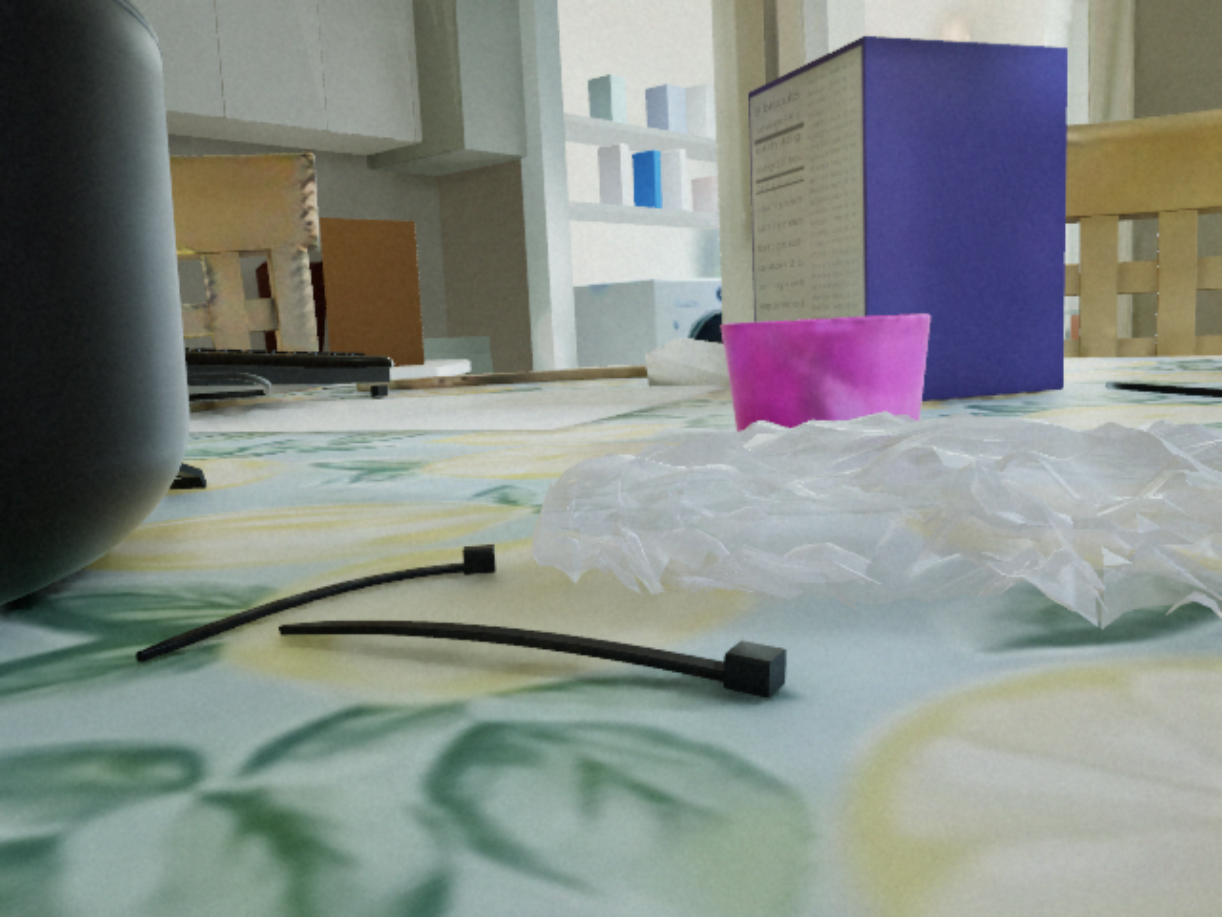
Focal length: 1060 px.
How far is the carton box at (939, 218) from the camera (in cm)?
44.2
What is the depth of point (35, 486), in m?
0.132
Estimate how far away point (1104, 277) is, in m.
0.892
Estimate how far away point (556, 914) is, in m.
0.066
